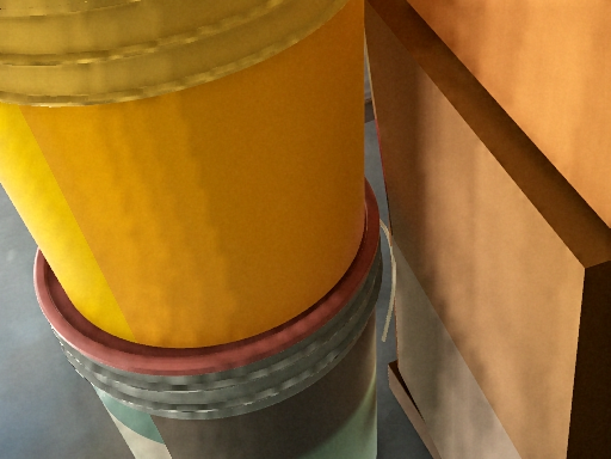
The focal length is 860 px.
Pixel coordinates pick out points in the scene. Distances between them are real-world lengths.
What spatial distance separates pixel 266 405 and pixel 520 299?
278 mm

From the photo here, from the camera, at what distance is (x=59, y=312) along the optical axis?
748 mm

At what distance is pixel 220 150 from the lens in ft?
1.842

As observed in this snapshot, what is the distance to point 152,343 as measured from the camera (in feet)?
2.329

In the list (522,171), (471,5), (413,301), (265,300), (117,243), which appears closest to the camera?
(522,171)

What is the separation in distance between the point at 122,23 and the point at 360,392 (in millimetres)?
495

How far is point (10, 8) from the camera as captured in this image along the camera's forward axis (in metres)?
0.461

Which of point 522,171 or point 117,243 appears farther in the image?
point 117,243

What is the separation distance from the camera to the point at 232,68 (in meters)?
0.518

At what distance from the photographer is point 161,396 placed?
2.393 ft

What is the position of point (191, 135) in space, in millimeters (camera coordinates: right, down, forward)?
(-72, -60, 546)

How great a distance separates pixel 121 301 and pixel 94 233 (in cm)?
8.1

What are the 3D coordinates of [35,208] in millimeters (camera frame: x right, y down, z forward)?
(-197, -15, 626)

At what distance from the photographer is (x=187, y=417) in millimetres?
748

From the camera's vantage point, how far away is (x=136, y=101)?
51.8 cm

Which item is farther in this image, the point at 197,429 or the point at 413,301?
the point at 413,301

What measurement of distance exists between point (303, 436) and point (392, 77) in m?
0.348

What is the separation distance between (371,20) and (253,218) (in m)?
0.196

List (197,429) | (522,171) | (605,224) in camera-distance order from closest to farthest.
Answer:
(605,224), (522,171), (197,429)

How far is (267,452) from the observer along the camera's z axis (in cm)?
80.2

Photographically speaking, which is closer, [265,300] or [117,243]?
[117,243]

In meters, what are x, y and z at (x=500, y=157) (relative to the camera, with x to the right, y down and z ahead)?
(0.119, -0.044, 0.522)

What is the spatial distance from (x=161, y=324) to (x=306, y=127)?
0.679 feet
